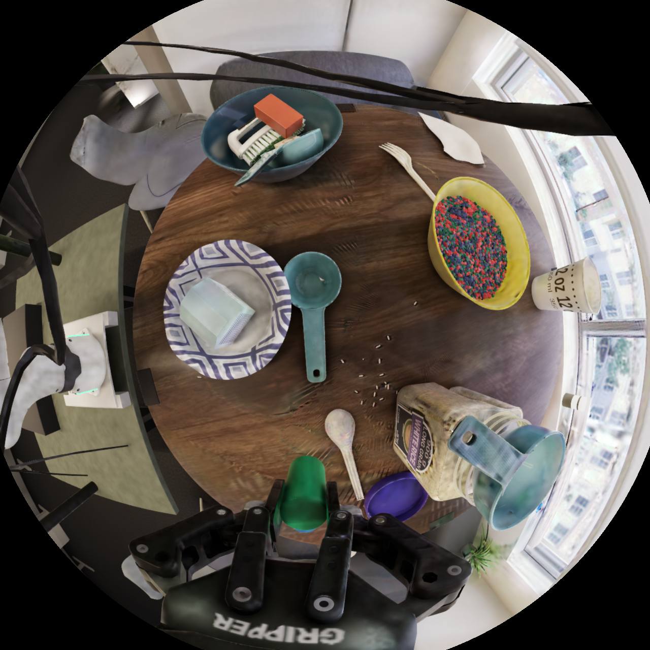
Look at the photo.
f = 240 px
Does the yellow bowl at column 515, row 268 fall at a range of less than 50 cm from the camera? Yep
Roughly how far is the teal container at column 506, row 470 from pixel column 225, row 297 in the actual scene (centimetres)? 26.3 cm
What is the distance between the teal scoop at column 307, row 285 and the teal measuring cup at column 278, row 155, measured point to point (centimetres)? 15.8 cm
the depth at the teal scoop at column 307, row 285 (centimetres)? 27.4 cm
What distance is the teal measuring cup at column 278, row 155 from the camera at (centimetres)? 21.8 cm
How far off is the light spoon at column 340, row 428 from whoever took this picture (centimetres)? 26.8 cm
